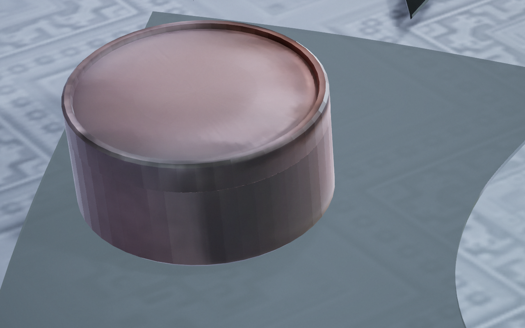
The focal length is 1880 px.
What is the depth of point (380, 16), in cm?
73.8
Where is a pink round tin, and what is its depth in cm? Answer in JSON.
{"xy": [208, 234], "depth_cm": 59.3}
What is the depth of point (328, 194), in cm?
62.1
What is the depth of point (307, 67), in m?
0.625
